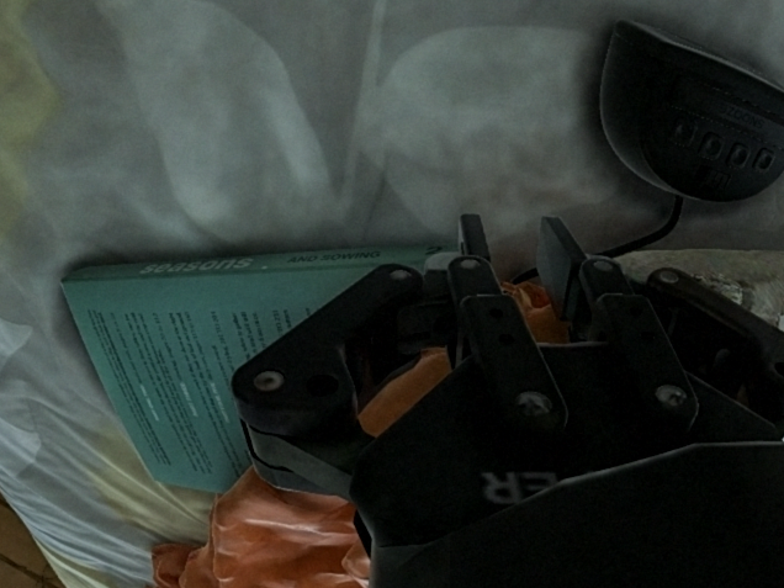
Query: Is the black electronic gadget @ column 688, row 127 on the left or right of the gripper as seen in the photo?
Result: Right.
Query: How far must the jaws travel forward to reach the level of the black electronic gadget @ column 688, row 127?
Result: ~1.3 centimeters.
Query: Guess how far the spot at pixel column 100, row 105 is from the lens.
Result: ~19.3 centimeters.
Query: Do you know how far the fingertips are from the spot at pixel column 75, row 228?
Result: ~22.5 centimeters.
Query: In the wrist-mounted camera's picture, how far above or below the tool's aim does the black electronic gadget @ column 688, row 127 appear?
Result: Up 4.4 centimeters.
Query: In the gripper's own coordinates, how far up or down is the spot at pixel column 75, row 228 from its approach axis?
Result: Down 1.4 centimeters.
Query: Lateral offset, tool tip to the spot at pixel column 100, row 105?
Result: Left 18.7 centimeters.
